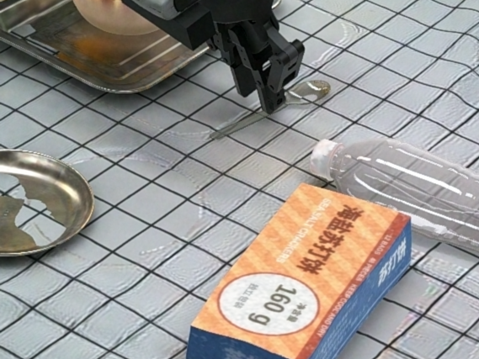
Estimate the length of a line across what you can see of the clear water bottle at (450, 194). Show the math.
Real size ≈ 6.5 cm
Endpoints: (433, 240), (462, 165)
Size in pixels = √((462 − 433)² + (240 − 165)²) = 80 px
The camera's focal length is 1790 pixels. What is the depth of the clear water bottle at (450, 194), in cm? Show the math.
Depth = focal length × real size ÷ size in pixels = 1790 × 6.5 ÷ 80 = 145.4 cm
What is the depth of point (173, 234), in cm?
142.1
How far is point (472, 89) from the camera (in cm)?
163.2
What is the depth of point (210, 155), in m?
1.513
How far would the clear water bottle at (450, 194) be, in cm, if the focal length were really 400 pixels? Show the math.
Depth = focal length × real size ÷ size in pixels = 400 × 6.5 ÷ 80 = 32.5 cm
